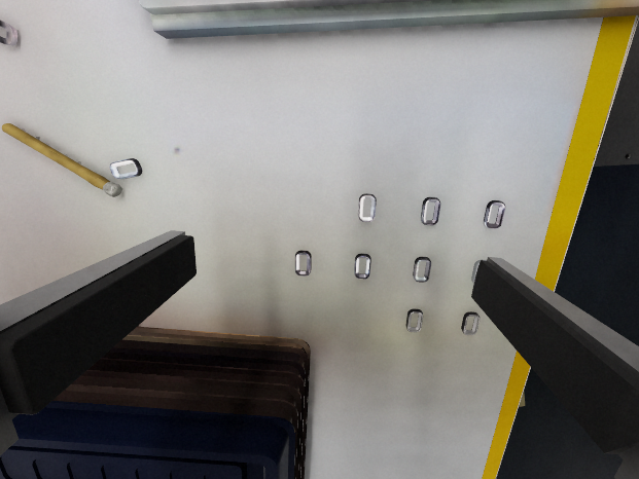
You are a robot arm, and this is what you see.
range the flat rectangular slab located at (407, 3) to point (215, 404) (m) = 0.20
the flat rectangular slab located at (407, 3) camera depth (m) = 0.11
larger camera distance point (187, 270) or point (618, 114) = point (618, 114)
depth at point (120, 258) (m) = 0.06
